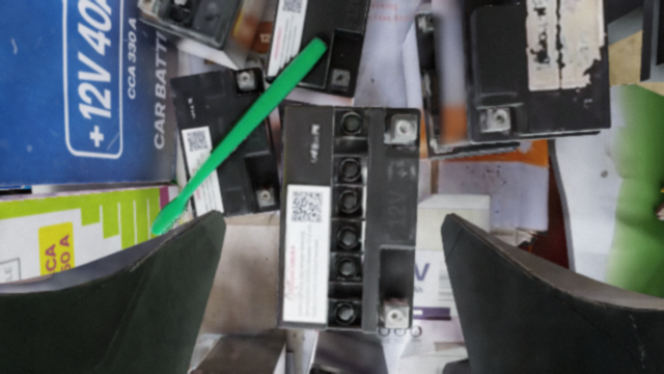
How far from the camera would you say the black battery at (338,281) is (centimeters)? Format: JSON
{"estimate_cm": 18.9}
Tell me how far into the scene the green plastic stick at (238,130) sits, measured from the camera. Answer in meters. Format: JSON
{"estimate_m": 0.284}
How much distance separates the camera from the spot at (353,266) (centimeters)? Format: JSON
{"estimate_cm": 19.1}
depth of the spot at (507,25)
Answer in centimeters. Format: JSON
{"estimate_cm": 19.8}
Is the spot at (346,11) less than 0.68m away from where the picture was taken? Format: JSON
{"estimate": true}
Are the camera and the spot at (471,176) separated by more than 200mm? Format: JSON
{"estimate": true}
